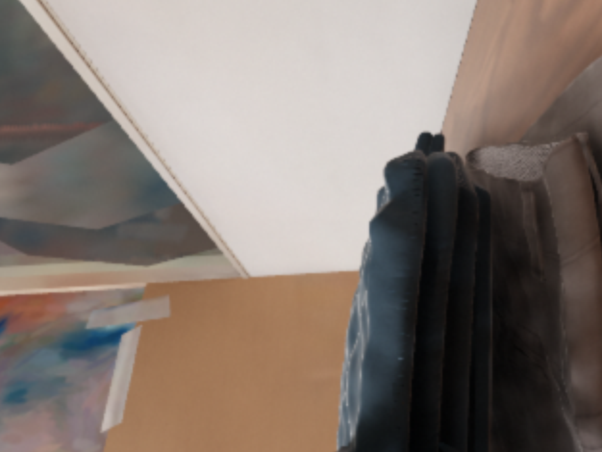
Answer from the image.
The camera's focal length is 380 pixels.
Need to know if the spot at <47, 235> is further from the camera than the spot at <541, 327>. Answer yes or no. Yes.
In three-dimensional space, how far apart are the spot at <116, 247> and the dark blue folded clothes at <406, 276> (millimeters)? About 850 millimetres.
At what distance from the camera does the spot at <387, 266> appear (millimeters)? About 127 millimetres.
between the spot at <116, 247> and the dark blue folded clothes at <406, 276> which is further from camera The spot at <116, 247>.
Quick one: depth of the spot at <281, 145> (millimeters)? About 486 millimetres.
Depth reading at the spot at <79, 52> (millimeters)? About 373 millimetres.
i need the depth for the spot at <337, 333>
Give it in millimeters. About 853 millimetres.
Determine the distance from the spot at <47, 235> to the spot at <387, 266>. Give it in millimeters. About 858 millimetres.
